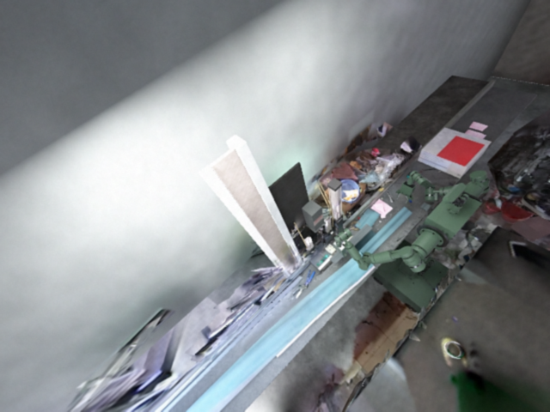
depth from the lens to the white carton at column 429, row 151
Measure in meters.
2.15 metres.

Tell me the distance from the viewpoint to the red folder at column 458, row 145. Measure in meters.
2.09 metres.

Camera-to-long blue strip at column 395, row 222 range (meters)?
1.98 metres.

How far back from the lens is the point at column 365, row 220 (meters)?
2.06 metres.

